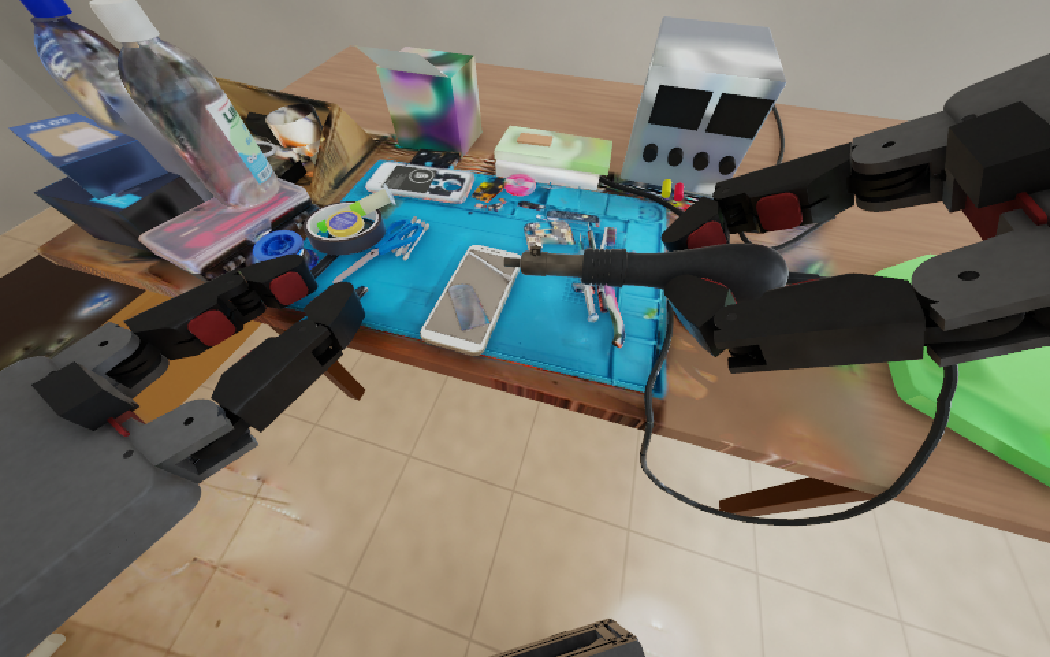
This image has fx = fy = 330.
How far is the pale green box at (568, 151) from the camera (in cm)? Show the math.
Actual span ≈ 17.3 cm
Edge pixels: (499, 141), (611, 158)
Span in the image = √((611 - 499)² + (158 - 141)²) = 113 px
Depth = focal length · actual span / span in the image = 330 · 17.3 / 113 = 50.5 cm
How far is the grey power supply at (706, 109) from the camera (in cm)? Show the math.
Actual span ≈ 15.5 cm
Edge pixels: (642, 92), (762, 125)
Span in the image = √((762 - 642)² + (125 - 92)²) = 124 px
Depth = focal length · actual span / span in the image = 330 · 15.5 / 124 = 41.2 cm
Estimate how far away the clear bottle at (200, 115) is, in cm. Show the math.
Actual span ≈ 7.3 cm
Edge pixels: (169, 142), (225, 95)
Span in the image = √((225 - 169)² + (142 - 95)²) = 73 px
Depth = focal length · actual span / span in the image = 330 · 7.3 / 73 = 33.0 cm
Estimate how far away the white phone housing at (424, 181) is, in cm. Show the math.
Actual span ≈ 15.6 cm
Edge pixels: (372, 175), (471, 188)
Span in the image = √((471 - 372)² + (188 - 175)²) = 100 px
Depth = focal length · actual span / span in the image = 330 · 15.6 / 100 = 51.5 cm
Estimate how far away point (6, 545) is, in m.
0.181
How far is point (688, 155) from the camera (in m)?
0.472
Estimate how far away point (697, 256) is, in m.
0.271
